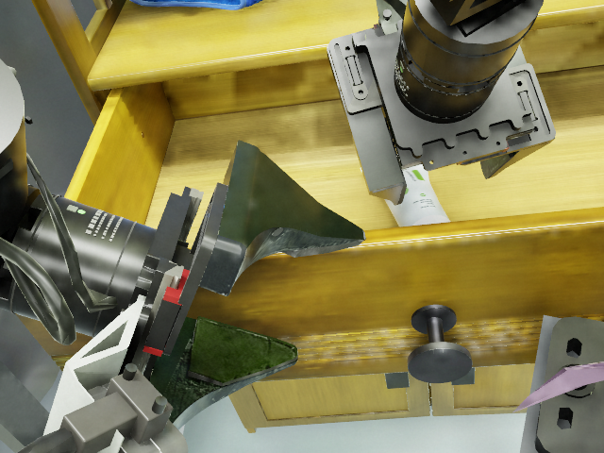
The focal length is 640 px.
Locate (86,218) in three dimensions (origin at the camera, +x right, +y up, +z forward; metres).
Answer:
(-0.096, 0.004, 0.283)

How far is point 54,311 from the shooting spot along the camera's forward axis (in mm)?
222

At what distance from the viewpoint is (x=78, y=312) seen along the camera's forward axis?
10.85 inches

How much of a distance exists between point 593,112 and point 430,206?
22.4cm

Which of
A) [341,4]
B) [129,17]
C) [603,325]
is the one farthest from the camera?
[129,17]

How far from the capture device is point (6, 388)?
0.649 metres

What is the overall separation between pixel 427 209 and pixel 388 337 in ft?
0.365

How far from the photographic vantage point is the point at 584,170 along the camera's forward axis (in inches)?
21.69

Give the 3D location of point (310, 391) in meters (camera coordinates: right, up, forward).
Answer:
(0.013, -0.234, 0.904)

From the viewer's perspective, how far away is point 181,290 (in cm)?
25.2

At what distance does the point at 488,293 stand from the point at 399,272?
6.1 centimetres

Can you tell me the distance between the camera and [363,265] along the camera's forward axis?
0.388m

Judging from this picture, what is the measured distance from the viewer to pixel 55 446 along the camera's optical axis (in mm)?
194

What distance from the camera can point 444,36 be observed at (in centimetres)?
26.9

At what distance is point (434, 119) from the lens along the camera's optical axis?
363mm

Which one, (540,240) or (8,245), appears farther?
(540,240)

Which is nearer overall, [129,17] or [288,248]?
[288,248]

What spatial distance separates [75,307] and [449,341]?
0.264 m

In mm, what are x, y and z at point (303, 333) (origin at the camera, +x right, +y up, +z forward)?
(1, -74, 440)

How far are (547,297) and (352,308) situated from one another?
4.89 inches

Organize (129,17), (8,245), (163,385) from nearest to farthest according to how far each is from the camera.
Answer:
(8,245), (163,385), (129,17)

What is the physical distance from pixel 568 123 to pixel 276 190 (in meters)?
0.405

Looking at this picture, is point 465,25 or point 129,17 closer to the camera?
point 465,25
